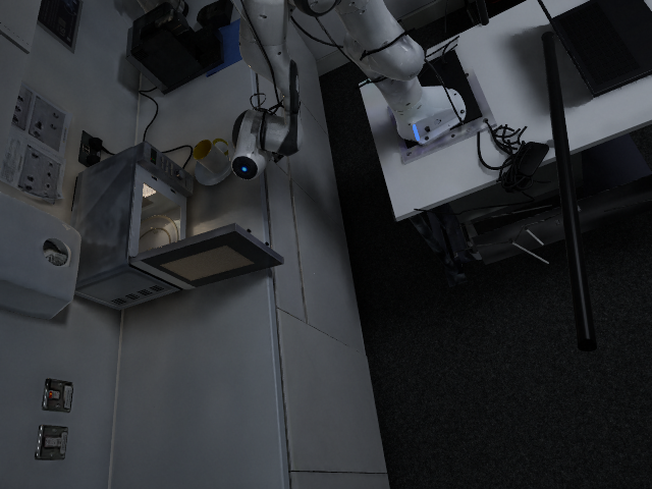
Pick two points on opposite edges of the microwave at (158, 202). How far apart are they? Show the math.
True size ≈ 48.8 cm
Endpoints: (141, 141), (182, 288)
Size in the image = sqrt((182 - 141)^2 + (288 - 141)^2) = 153 px
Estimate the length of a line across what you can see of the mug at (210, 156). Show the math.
True size ≈ 10.0 cm
Endpoints: (210, 141), (210, 170)
Size in the image = 170 - 141 = 29 px
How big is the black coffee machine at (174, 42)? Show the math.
True size ≈ 36.6 cm
Endpoints: (133, 65), (212, 22)
Size in the image = sqrt((212 - 133)^2 + (65 - 22)^2) = 90 px
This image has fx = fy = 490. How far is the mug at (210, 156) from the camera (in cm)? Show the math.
Depth = focal length * true size / size in the image = 490 * 10.0 / 29 = 169.0 cm
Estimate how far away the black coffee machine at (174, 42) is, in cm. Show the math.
Depth = focal length * true size / size in the image = 490 * 36.6 / 90 = 199.3 cm
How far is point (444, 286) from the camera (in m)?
2.157
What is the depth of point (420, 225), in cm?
167.0
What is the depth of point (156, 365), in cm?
152.5
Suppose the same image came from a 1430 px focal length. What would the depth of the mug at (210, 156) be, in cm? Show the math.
Depth = focal length * true size / size in the image = 1430 * 10.0 / 29 = 493.1 cm
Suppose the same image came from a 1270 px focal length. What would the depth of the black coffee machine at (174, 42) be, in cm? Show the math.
Depth = focal length * true size / size in the image = 1270 * 36.6 / 90 = 516.5 cm
